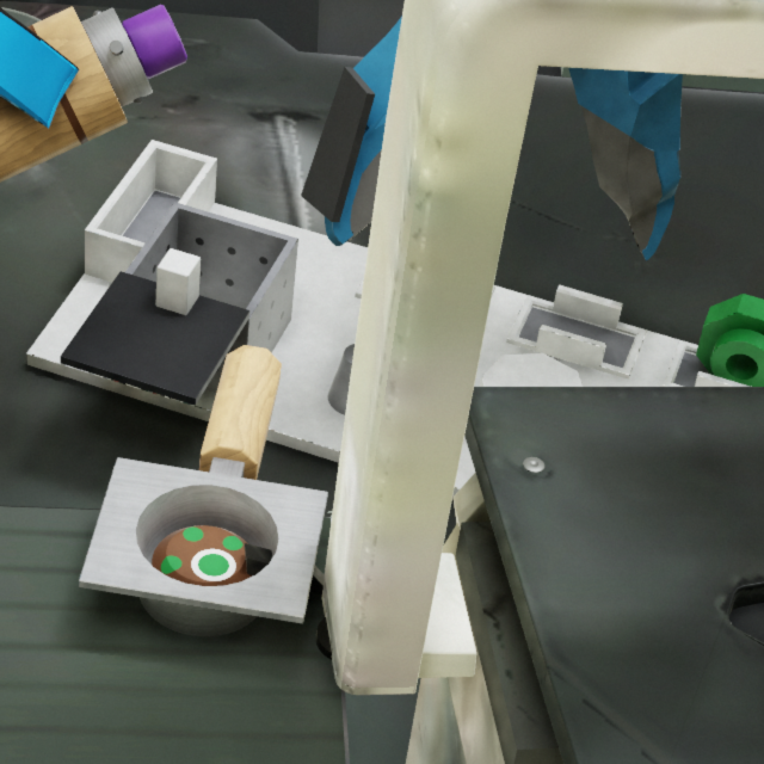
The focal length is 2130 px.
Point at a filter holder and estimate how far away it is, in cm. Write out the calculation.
Location: (129, 535)
Edges: (117, 457), (322, 521)
Apparent size = √((322 - 117)² + (521 - 457)²) = 215 px
Real size ≈ 6.5 cm
Depth = focal length · real size / apparent size = 2130 · 6.5 / 215 = 64.4 cm
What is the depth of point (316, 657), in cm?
61.4
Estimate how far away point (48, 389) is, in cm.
91.2
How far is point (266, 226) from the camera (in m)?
0.994
